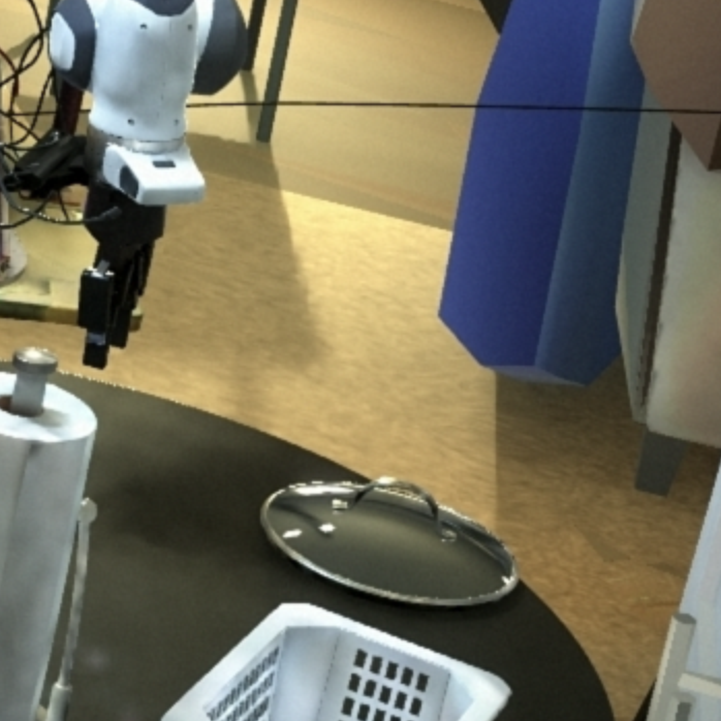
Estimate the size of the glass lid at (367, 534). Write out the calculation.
True size: about 25.2 cm
Endpoints: (264, 500), (516, 584)
Apparent size = sqrt((516 - 264)^2 + (584 - 500)^2) = 266 px
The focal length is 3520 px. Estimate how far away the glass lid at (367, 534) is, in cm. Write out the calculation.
Depth = focal length * true size / apparent size = 3520 * 25.2 / 266 = 333.5 cm
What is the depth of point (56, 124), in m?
3.97
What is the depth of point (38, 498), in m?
2.68
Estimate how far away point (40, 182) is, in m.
3.12
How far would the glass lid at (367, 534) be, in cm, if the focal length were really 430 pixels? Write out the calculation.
Depth = focal length * true size / apparent size = 430 * 25.2 / 266 = 40.7 cm
